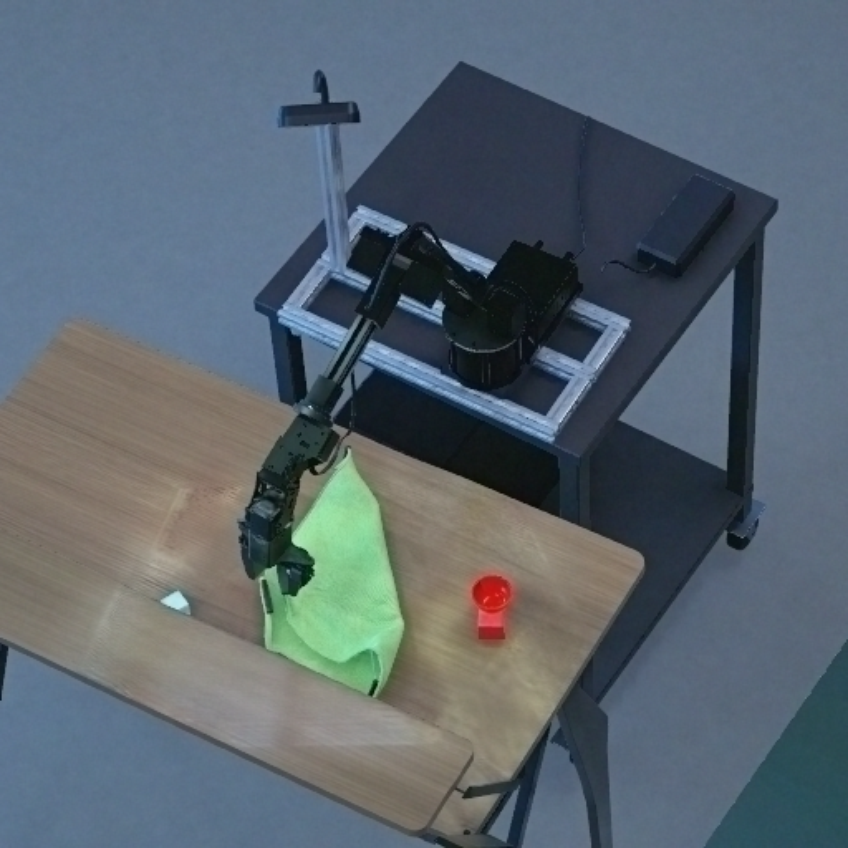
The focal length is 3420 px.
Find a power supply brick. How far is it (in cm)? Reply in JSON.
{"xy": [663, 242], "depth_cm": 415.1}
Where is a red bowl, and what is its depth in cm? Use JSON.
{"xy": [497, 592], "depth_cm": 385.9}
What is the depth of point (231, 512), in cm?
398.9
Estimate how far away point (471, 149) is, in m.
4.307
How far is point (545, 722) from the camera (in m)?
3.790
